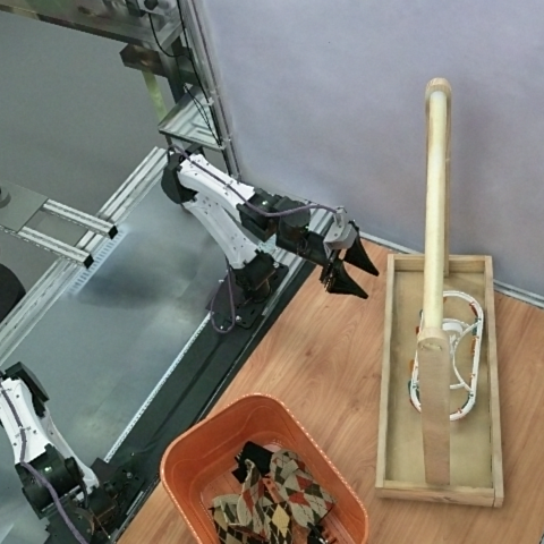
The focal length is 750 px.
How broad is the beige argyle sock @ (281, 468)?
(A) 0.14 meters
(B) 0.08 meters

(B)

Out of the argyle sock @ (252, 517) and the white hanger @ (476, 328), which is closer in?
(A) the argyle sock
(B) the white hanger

(A)

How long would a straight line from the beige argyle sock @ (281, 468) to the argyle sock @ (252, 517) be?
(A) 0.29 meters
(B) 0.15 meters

(B)

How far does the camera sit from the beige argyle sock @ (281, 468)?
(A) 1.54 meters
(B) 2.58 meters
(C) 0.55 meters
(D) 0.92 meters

(A)

